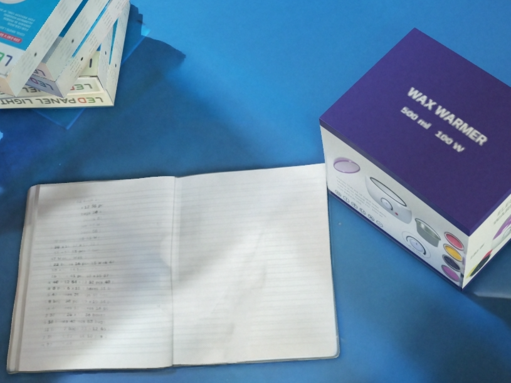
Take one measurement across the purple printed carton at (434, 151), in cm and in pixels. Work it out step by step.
Physical span ≈ 21.7 cm
Opposite edges: (377, 229), (492, 75)
Span in the image = √((492 - 377)² + (229 - 75)²) = 192 px
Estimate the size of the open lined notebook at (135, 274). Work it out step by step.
Physical span ≈ 37.9 cm
Opposite edges: (17, 284), (331, 260)
Span in the image = √((331 - 17)² + (284 - 260)²) = 315 px
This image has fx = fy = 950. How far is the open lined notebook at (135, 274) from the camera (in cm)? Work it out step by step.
Distance from the camera = focal length × physical span / span in the image = 950 × 37.9 / 315 = 114.3 cm
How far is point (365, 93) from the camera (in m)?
1.017
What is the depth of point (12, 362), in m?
1.114
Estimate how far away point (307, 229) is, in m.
1.125
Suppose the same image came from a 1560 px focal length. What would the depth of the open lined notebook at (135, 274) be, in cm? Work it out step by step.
Distance from the camera = focal length × physical span / span in the image = 1560 × 37.9 / 315 = 187.7 cm
